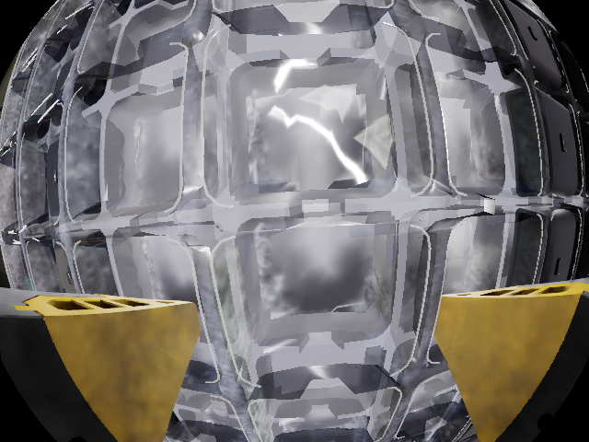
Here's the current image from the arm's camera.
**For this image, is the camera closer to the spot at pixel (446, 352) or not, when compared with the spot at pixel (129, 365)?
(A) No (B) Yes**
A

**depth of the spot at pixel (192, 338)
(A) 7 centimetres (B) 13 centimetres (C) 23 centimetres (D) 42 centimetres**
A

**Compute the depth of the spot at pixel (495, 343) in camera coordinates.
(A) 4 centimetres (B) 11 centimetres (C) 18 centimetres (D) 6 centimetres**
A

